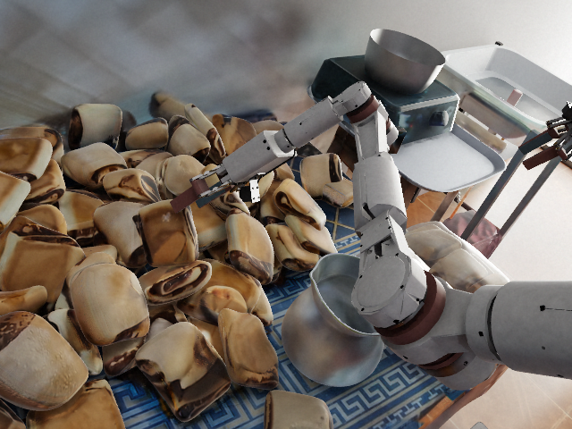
* **viewer distance to the golden pastry at <247, 332>:** 77.9 centimeters
* **distance from the grey round container at <416, 59> to the golden pastry at <247, 332>:** 98.0 centimeters
* **range to the marbled pastry at <189, 363>:** 72.8 centimeters
* **the rolled pastry at <246, 240> z distance from camera:** 88.7 centimeters
* **farther one between point <29, 211> and the grey round container at <416, 59>:** the grey round container at <416, 59>
* **closer to viewer point <297, 134> vs point <124, 240>:** point <297, 134>
* **viewer distance to point <230, 216>:** 90.0 centimeters
